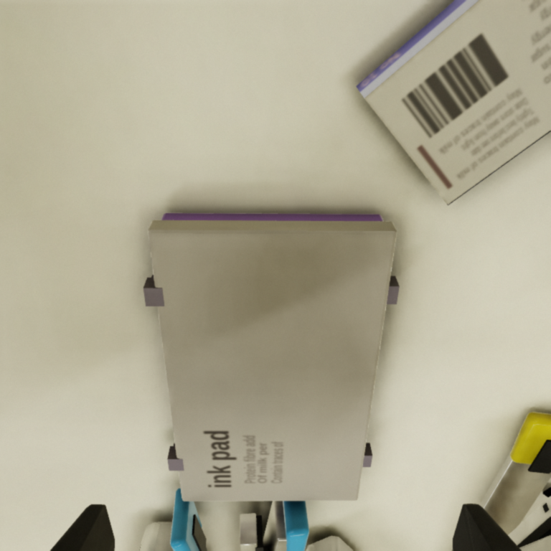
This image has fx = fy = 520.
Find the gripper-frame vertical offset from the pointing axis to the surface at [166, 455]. 3.8 centimeters down
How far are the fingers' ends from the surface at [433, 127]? 8.5 centimeters
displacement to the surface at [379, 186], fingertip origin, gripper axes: 2.3 centimeters right, 5.3 centimeters up and 5.0 centimeters forward
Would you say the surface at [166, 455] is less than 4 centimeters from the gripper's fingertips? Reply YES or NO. NO
